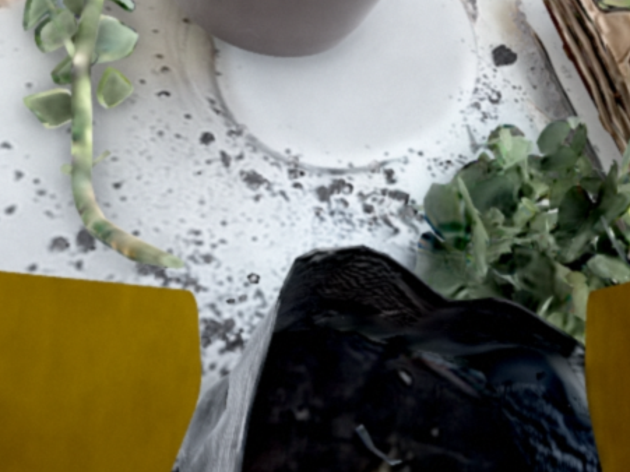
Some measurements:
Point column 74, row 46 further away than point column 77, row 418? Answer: yes
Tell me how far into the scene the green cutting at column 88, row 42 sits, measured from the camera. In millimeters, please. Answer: 297 millimeters
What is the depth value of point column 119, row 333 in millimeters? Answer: 72 millimeters
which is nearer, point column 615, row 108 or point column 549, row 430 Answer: point column 549, row 430
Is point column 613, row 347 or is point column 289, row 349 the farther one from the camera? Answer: point column 289, row 349
